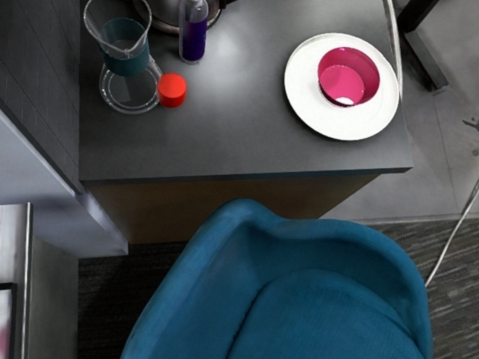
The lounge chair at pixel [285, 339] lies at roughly 46.1 inches from the camera.
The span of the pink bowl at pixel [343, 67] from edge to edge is 4.7 inches.
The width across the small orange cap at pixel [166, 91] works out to 1.9 inches.
